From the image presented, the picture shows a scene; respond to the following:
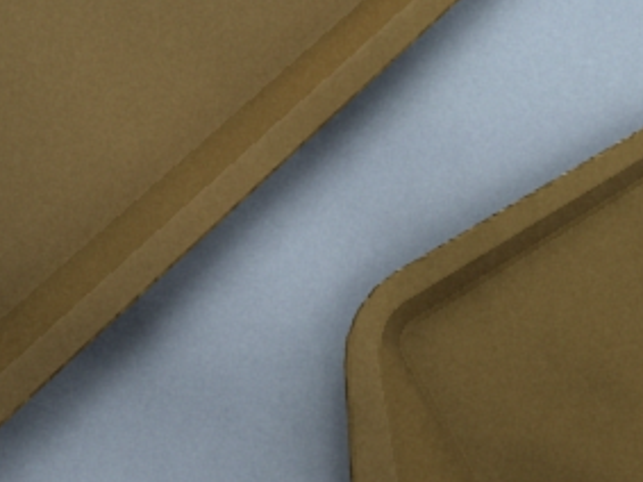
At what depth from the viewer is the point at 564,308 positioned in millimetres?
232

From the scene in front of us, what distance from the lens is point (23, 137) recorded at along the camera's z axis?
0.644 feet

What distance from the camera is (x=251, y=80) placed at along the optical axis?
0.210 meters

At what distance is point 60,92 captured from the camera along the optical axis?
199 mm

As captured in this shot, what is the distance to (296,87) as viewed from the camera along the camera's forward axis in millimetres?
205

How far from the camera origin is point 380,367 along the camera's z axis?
0.198 meters

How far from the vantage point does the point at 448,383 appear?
0.721 feet

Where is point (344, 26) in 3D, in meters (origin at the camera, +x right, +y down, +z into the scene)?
(0.009, -0.056, 0.214)

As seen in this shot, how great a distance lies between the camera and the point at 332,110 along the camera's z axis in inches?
7.97

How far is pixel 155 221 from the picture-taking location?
0.631 ft
